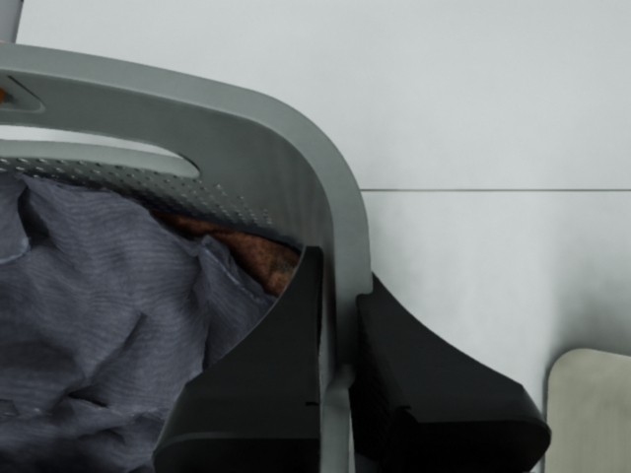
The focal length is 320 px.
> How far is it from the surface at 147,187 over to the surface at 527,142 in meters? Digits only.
0.324
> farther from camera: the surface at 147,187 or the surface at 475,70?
surface at 475,70
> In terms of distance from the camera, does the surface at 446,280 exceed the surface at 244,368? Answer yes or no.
yes
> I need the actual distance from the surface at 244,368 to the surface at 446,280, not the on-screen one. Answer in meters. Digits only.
0.255
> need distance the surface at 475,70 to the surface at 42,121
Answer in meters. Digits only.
0.345
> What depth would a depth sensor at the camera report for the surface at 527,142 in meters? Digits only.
0.298
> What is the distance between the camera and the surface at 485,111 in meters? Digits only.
0.303
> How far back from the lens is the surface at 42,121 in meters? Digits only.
0.126
